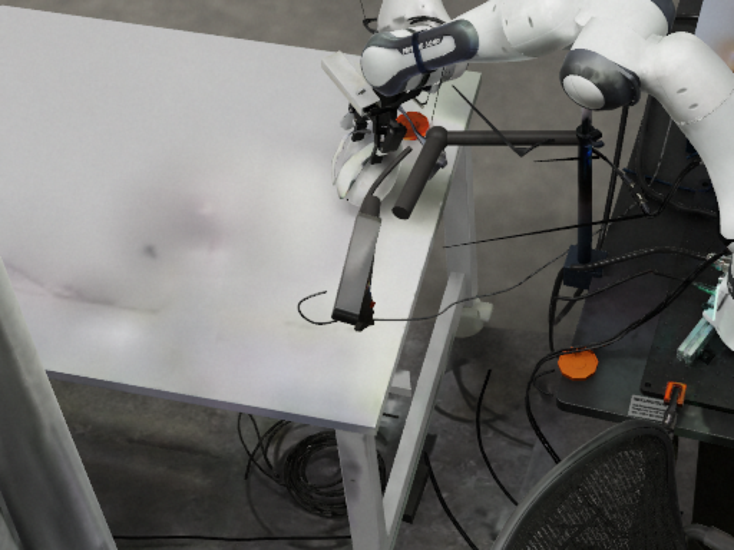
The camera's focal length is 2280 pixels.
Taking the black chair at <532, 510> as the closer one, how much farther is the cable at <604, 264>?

Around 0.49 m deeper.

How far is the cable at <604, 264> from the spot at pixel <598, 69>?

Around 0.59 m.

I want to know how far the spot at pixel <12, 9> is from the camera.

Approximately 4.29 m.

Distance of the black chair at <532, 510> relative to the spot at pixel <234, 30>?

I'd say 2.22 m.

